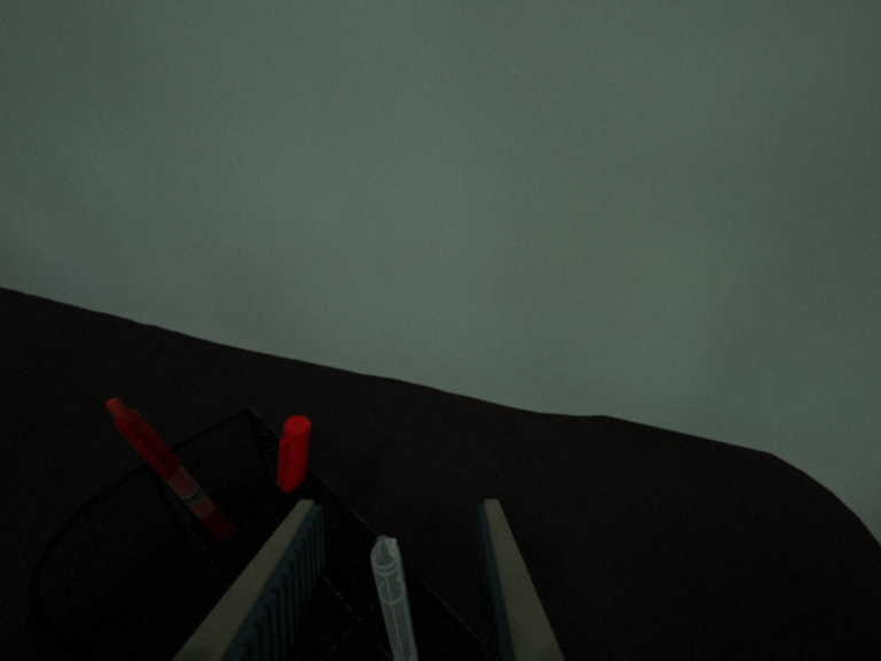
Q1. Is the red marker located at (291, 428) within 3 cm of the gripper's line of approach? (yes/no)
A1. no

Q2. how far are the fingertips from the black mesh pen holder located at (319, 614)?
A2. around 14.1 cm

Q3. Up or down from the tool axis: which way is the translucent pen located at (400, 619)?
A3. down

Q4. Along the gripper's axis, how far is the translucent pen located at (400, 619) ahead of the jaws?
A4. around 3.5 cm

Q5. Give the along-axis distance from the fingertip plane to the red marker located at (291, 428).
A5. around 7.2 cm

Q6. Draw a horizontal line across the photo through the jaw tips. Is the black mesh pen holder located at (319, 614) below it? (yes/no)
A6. yes

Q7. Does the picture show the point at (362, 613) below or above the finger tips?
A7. below

